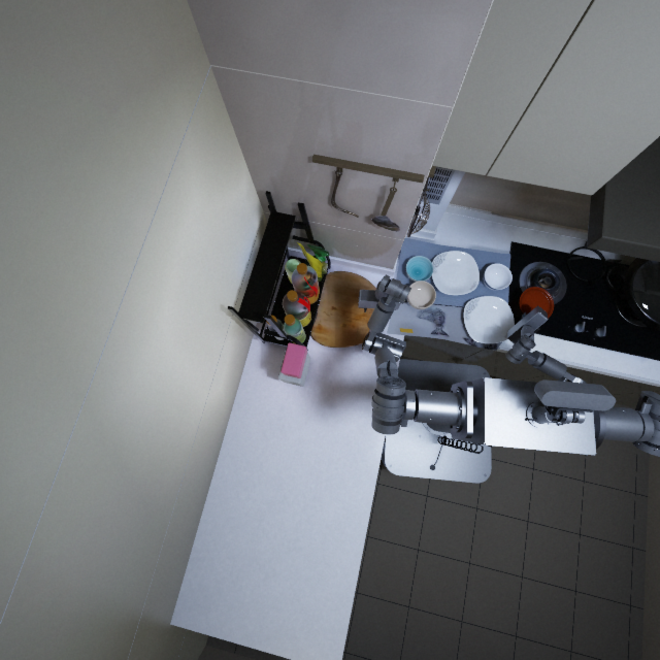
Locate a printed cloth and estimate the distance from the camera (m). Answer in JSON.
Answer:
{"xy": [432, 325], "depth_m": 1.624}

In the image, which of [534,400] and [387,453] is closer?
[534,400]

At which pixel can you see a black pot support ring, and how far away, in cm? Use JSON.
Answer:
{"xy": [569, 258], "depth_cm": 162.7}

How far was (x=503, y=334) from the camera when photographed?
62.34 inches

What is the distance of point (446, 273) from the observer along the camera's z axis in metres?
1.670

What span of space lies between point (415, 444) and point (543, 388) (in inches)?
46.01

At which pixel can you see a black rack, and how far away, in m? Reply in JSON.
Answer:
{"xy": [259, 284], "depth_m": 1.254}

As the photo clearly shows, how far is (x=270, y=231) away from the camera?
4.263 ft

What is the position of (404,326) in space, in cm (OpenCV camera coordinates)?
(33.0, -1.6, 162.6)

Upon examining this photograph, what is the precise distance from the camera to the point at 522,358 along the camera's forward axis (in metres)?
1.321

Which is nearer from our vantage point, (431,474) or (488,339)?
(488,339)

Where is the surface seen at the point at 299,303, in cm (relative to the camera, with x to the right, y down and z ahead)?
(-11.3, -9.8, 137.5)

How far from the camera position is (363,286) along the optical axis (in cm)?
164.9

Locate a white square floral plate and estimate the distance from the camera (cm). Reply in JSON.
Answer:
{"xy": [463, 279], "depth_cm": 166.1}

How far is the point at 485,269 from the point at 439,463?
38.66 inches

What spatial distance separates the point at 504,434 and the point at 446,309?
0.776 m

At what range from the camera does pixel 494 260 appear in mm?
1686

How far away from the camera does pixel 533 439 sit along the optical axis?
0.950 meters

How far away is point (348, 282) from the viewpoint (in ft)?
5.429

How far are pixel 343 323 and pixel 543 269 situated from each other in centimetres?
91.4

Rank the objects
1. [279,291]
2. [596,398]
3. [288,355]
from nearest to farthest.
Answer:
[596,398] < [288,355] < [279,291]
